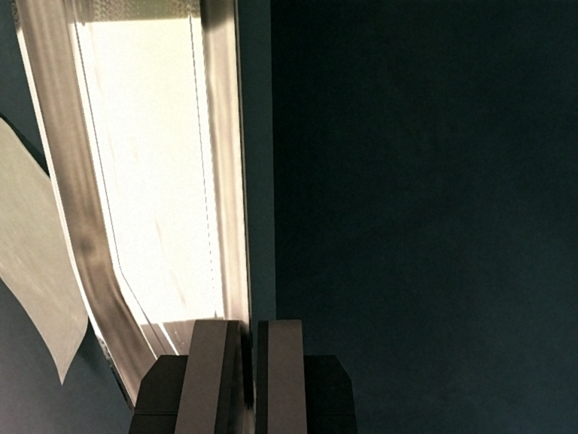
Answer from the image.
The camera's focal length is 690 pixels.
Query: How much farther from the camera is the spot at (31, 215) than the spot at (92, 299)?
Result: approx. 5.9 centimeters
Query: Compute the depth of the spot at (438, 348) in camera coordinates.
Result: approx. 18.7 centimeters
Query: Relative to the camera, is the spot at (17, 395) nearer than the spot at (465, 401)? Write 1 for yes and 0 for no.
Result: 0
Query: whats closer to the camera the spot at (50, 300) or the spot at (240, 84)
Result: the spot at (240, 84)
